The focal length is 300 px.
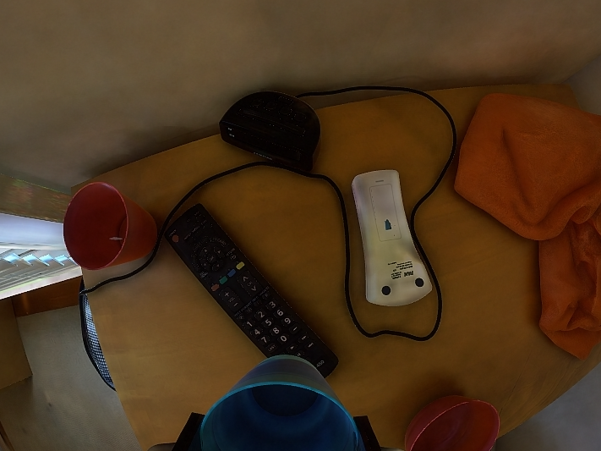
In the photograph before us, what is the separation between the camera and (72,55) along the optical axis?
0.14 metres

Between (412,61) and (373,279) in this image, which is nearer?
(373,279)

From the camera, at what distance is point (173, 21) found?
0.16 meters

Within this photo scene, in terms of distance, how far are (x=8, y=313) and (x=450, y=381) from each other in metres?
1.79

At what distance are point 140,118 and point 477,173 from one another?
36.2 centimetres

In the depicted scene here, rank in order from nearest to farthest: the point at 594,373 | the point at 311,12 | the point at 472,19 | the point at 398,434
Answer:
the point at 311,12 → the point at 472,19 → the point at 398,434 → the point at 594,373

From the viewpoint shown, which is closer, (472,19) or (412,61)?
(472,19)

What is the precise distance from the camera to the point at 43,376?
971 mm

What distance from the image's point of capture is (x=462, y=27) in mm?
231

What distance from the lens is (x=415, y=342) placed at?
0.30m

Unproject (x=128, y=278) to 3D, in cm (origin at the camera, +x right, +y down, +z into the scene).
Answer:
(-19.2, 6.0, 29.6)

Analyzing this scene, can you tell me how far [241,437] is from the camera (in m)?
0.15

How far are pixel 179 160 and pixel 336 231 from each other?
188mm

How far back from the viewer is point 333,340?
29.5 centimetres

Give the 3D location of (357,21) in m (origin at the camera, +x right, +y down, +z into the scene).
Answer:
(0.049, -0.171, 0.210)

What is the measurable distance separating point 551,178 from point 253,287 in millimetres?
340

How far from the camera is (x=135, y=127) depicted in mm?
274
